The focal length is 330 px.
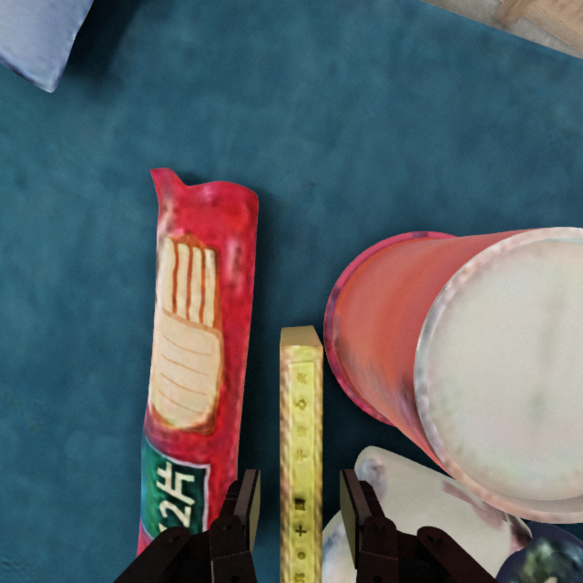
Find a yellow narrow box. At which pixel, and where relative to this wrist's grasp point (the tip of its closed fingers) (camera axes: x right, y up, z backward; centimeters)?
[298, 557], offset (-0.1, -2.2, 1.2)

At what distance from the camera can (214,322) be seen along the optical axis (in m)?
0.16

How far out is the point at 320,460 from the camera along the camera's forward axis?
0.15 metres

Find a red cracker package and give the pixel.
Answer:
(191, 225)

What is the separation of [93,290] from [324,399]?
0.16 metres

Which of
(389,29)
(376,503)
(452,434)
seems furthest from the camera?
(389,29)

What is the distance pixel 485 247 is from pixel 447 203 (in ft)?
0.40

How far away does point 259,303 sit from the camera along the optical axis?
0.21 m

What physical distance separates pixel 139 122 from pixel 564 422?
0.833 feet

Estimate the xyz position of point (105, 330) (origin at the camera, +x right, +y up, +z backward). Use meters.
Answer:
(-0.116, -0.024, -0.208)

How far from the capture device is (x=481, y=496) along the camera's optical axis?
0.10 metres

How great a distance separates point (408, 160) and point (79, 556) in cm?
32.3

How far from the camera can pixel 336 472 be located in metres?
0.21

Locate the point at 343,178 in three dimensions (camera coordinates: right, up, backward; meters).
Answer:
(0.033, 0.070, -0.208)

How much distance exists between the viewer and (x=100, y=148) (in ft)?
0.68

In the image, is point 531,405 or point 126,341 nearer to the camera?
point 531,405

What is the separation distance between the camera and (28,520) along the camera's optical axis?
0.21m

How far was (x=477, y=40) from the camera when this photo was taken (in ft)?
0.68

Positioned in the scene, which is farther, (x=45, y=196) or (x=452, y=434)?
(x=45, y=196)
